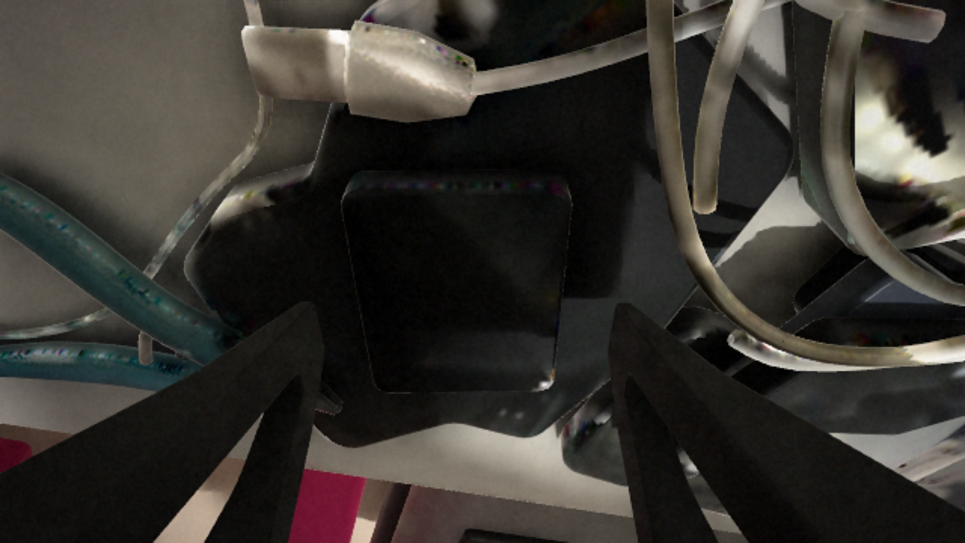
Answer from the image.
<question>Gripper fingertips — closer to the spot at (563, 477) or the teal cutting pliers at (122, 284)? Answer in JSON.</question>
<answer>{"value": "teal cutting pliers at (122, 284)"}</answer>
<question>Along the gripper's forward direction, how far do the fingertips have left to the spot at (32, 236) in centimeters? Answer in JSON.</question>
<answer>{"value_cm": 1.1}</answer>
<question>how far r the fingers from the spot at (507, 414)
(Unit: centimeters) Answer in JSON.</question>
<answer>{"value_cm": 4.6}</answer>
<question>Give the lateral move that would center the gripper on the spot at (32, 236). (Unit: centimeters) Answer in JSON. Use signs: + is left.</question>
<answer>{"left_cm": 9.1}</answer>
